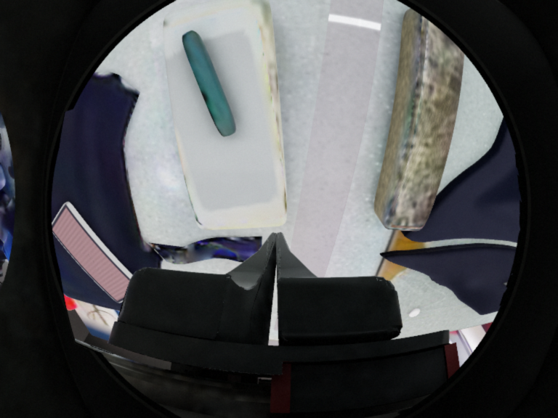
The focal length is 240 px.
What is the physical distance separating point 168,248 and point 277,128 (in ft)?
0.687

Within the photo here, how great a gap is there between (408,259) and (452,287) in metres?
0.129

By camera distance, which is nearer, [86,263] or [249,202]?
[249,202]

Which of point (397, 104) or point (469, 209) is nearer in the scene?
point (397, 104)

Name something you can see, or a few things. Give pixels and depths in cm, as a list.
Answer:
- mottled rectangular block [414, 119]: 16.9 cm
- pinkish flat rectangle [65, 218]: 24.4 cm
- small dark cloth strip [170, 252]: 28.5 cm
- flat straight strip [321, 177]: 23.8 cm

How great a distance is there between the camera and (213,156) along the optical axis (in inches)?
7.21

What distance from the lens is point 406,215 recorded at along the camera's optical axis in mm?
209

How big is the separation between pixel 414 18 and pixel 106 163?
0.339 metres

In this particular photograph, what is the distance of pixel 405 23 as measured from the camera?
156 millimetres

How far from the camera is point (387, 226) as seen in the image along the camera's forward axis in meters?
0.217

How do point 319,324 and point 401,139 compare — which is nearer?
point 319,324

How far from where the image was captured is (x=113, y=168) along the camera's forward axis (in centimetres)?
22.5

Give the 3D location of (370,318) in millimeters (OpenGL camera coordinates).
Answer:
(14, -17, -32)

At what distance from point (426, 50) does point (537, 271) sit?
213mm

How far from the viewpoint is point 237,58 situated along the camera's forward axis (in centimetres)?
14.9

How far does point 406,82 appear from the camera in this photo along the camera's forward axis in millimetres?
170

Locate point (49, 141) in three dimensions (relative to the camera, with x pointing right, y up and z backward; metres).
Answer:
(-0.015, 0.004, -0.010)

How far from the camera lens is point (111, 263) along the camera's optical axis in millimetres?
276
